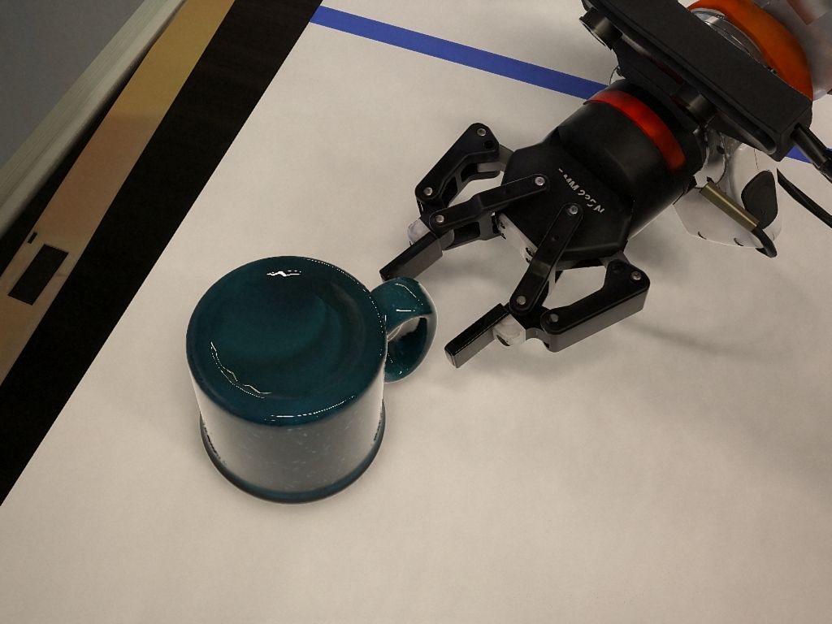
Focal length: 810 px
(1) Edge to edge, how wide is the dark teal mug, in inches?
Solution: 3.8 inches, roughly.
(2) Estimate the camera's range to the dark teal mug. (in inches)
Solution: About 14.7 inches.
